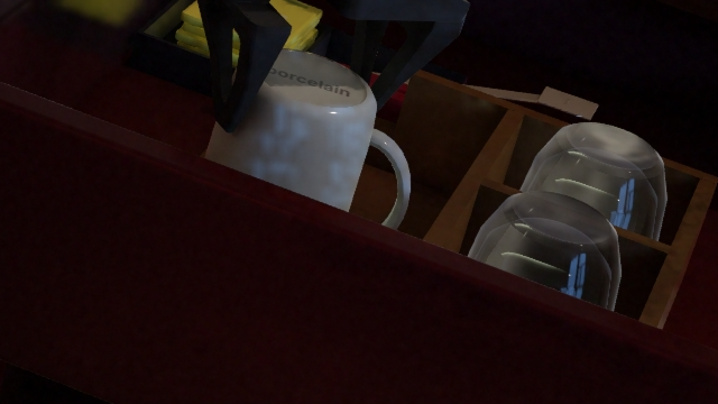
How far off is the flat off-white strip at pixel (588, 109) from pixel (211, 391)? Reply in plain English.
Approximately 15.0 inches.

How far into the scene is the flat off-white strip at pixel (588, 109), counting from the camera? Reply in plain English.
Depth: 55.8 inches.

Between pixel (306, 283) and pixel (365, 168), which is further from where the shot was taken? Reply in plain English.
Pixel (365, 168) is further.

I want to know how far pixel (146, 180) is from the camera. Reply in plain English.
Pixel (146, 180) sits about 42.9 inches away.

